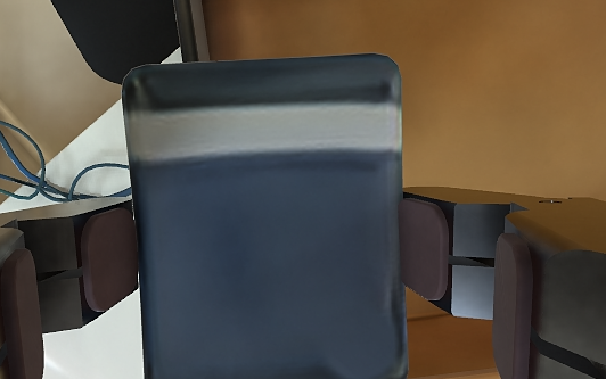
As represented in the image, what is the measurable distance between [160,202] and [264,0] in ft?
0.597

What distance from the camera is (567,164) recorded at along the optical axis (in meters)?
0.318

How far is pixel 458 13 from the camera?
11.89 inches

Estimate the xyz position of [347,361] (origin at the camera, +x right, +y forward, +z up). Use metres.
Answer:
(0.015, 0.158, -0.058)

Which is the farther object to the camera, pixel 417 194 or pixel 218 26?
pixel 218 26

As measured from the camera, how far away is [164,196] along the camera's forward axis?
0.155 meters

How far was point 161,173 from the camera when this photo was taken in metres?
0.155

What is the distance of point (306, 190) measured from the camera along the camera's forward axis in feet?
0.518

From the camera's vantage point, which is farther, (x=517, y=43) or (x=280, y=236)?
(x=517, y=43)

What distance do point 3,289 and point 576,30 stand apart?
33.9 cm

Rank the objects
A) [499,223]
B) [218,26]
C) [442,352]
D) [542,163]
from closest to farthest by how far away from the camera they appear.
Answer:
[499,223], [442,352], [218,26], [542,163]

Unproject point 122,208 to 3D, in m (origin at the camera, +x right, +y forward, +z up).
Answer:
(-0.060, 0.150, -0.006)

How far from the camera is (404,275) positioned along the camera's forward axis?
161 millimetres

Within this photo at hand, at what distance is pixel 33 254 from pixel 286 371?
8.8 cm

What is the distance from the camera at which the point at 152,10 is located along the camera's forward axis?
29.46 inches

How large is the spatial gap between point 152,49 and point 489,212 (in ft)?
2.386

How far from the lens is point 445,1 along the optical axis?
0.301 metres

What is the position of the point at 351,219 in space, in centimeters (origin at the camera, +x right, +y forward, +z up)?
(1.6, 16.0, -1.0)

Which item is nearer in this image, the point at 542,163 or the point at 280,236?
the point at 280,236

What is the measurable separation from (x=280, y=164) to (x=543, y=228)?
0.280 feet

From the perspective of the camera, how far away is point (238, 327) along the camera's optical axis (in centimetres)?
15.4

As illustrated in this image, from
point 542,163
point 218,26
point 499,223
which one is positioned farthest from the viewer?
point 542,163

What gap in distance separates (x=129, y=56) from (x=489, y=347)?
27.19 inches
